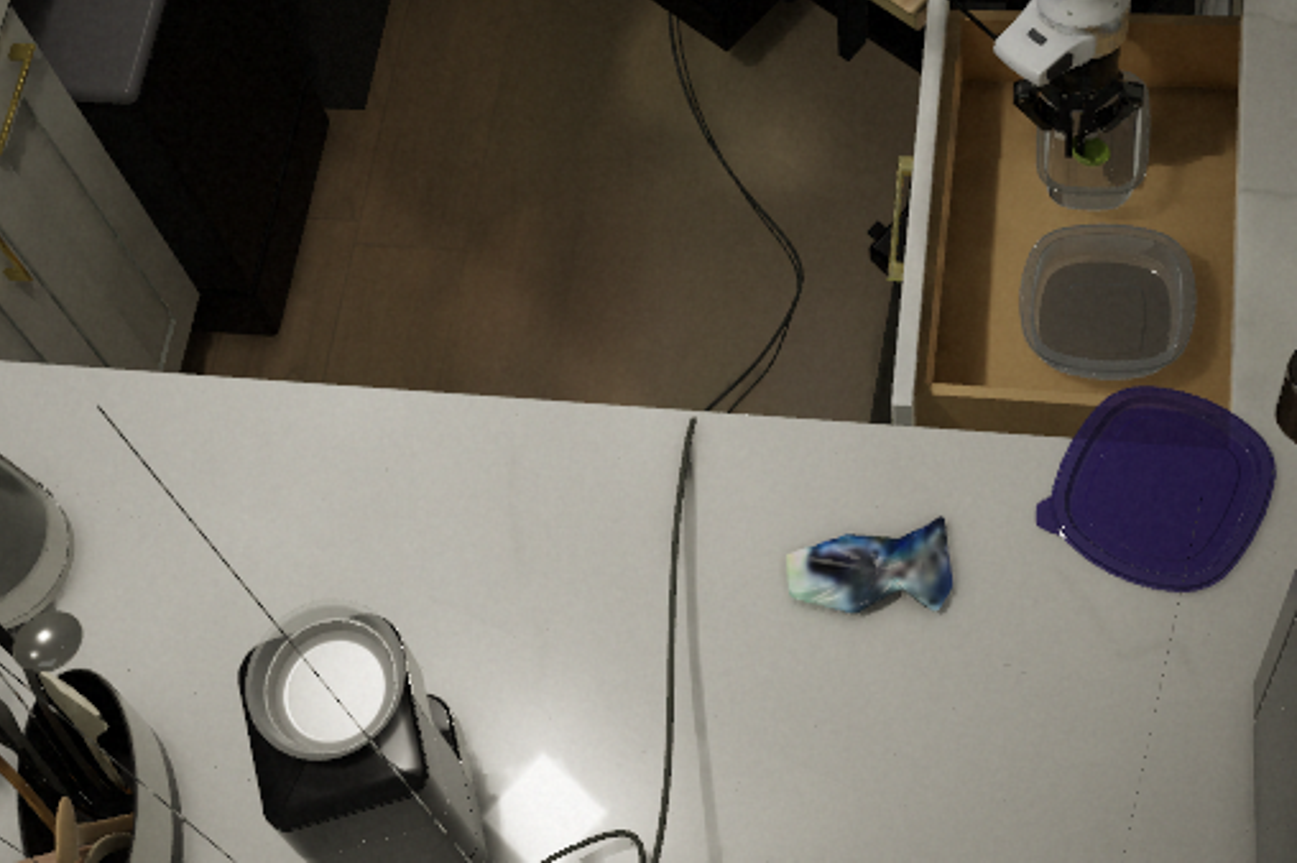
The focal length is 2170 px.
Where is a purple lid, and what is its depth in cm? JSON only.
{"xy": [1129, 529], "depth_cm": 192.7}
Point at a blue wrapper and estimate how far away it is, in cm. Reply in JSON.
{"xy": [848, 575], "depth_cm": 195.2}
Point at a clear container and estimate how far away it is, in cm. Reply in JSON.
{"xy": [1109, 315], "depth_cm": 225.4}
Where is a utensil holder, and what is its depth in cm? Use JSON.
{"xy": [75, 780], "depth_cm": 196.4}
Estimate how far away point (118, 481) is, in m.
2.16
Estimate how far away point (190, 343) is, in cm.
334.2
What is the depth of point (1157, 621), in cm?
188.8
